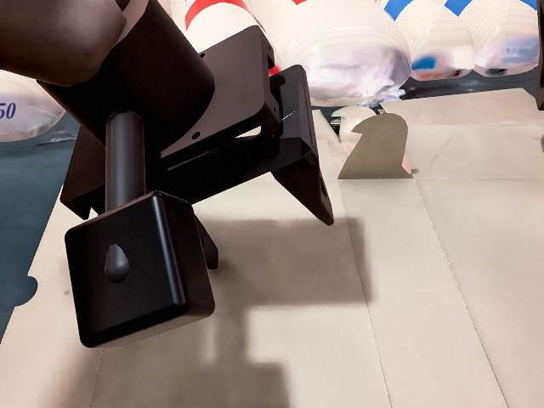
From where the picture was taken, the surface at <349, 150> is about 43 centimetres away.
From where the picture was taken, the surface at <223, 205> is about 38 centimetres away.
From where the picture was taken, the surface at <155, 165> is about 23 centimetres away.
